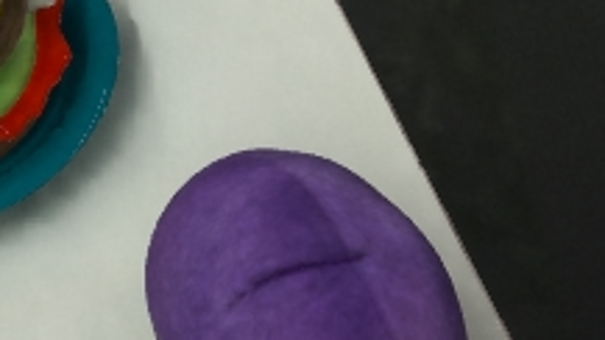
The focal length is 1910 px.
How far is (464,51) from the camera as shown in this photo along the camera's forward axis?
1.461 m

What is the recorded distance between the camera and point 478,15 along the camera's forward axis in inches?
58.21

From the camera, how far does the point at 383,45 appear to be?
1.469 meters

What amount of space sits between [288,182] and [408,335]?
0.137ft

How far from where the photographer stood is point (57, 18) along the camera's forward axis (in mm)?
493

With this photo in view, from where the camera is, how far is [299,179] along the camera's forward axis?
0.410m

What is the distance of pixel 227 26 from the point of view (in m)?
0.519

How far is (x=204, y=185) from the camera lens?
419 millimetres

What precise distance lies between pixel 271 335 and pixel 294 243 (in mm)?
20

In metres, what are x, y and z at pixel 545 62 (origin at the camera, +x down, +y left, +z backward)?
(-0.081, -0.182, -1.450)

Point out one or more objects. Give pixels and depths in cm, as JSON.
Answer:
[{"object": "purple rounded toy", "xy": [282, 255], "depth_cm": 39.8}]

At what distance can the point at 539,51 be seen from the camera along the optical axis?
145.6 cm

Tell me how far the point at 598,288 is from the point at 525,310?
0.054m

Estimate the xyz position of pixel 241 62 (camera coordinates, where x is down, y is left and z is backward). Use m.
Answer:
(-0.029, 0.016, -0.512)
